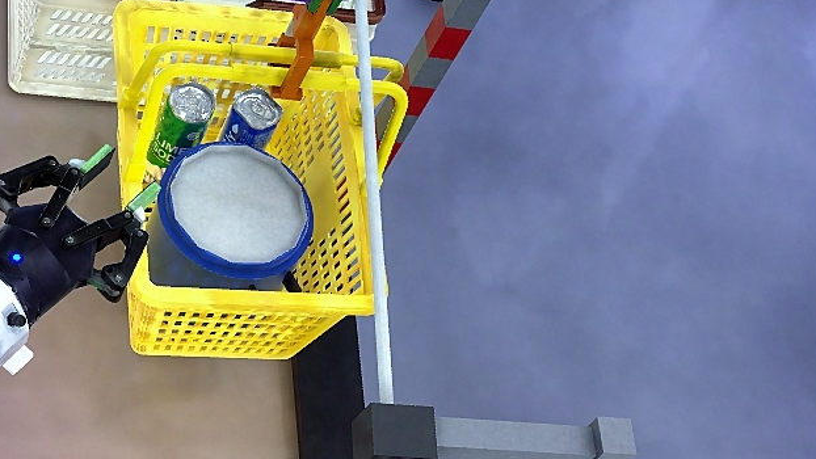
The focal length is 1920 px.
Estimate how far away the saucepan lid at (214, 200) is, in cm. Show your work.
Real size ~ 16.2 cm
Endpoints: (162, 174), (308, 247)
Size in pixels = sqrt((308 - 162)**2 + (247 - 174)**2) = 163 px
Distance from the camera = focal length * real size / size in pixels = 1920 * 16.2 / 163 = 190.8 cm
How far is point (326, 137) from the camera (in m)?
2.00
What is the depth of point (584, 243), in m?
3.44
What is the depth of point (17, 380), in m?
1.96
